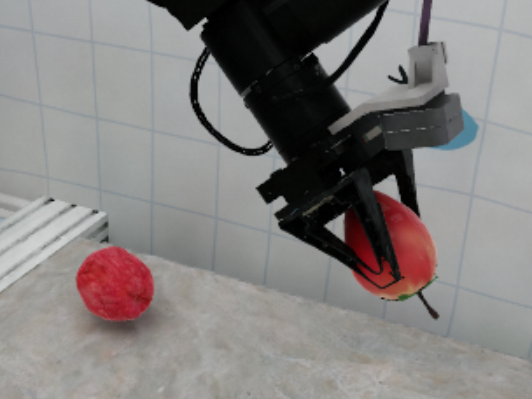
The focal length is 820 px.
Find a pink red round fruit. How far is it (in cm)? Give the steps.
Position in the image: (126, 291)
Edges: (86, 257), (142, 313)
Apparent size = sqrt((142 - 86)**2 + (313 - 257)**2) = 79 px
Actual size ~ 7.1 cm
Depth = focal length * actual size / apparent size = 820 * 7.1 / 79 = 73.7 cm
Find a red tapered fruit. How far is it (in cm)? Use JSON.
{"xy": [420, 247], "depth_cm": 53.2}
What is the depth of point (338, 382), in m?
0.708
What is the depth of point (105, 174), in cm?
91.6
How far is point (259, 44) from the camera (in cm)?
51.7
